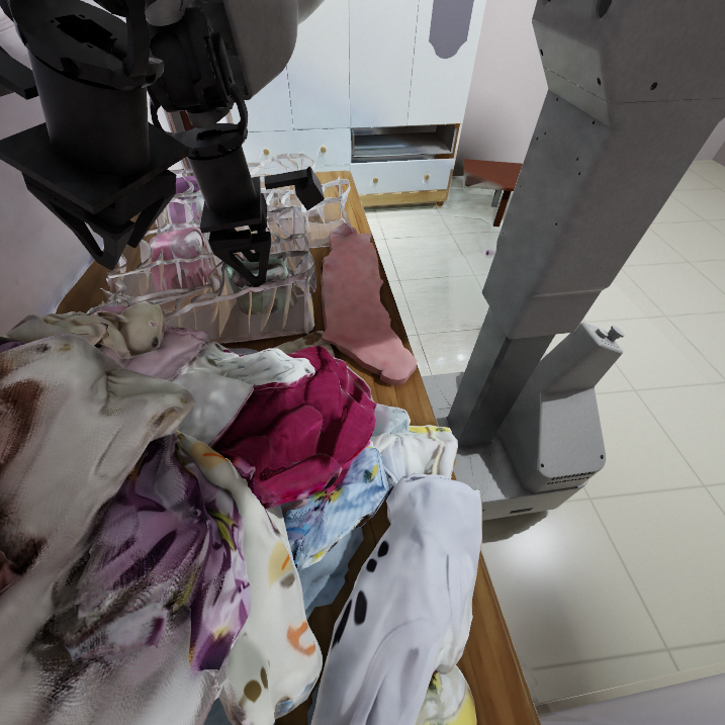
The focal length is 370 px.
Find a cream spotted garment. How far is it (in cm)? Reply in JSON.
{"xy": [263, 677], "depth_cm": 21.7}
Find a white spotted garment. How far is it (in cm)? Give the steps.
Location: (408, 620)
Edge pixels: (342, 609), (460, 658)
Span in the image = √((460 − 342)² + (658 − 609)²) = 128 px
Real span ≈ 9.3 cm
Depth = focal length × real span / span in the image = 370 × 9.3 / 128 = 26.9 cm
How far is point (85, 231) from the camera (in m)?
0.295
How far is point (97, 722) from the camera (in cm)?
17.4
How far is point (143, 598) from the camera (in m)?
0.187
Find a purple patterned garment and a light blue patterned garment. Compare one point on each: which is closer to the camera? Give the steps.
Purple patterned garment: at (170, 544), depth ≈ 19.5 cm
Light blue patterned garment: at (346, 492), depth ≈ 31.4 cm
Compare the depths: 19.5 < 31.4
Closer to the camera: purple patterned garment
